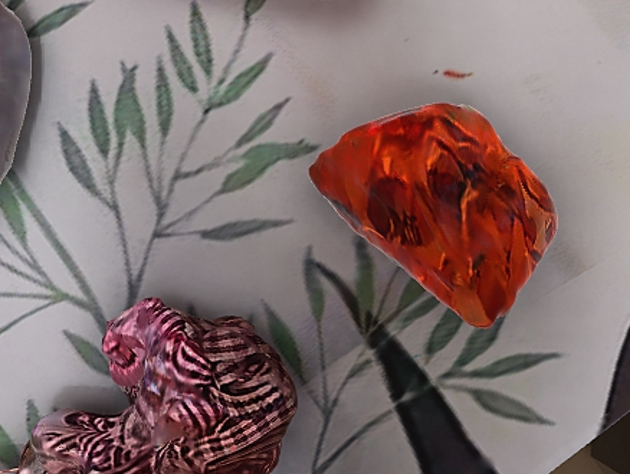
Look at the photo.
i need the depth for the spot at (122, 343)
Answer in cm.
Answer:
The spot at (122, 343) sits about 22.2 cm away.
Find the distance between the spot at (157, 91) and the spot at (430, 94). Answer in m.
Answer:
Somewhere around 0.079 m.
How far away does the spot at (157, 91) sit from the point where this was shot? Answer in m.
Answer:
About 0.240 m from the camera.
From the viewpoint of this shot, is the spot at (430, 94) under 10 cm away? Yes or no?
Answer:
no
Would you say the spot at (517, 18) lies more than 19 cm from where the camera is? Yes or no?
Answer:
yes
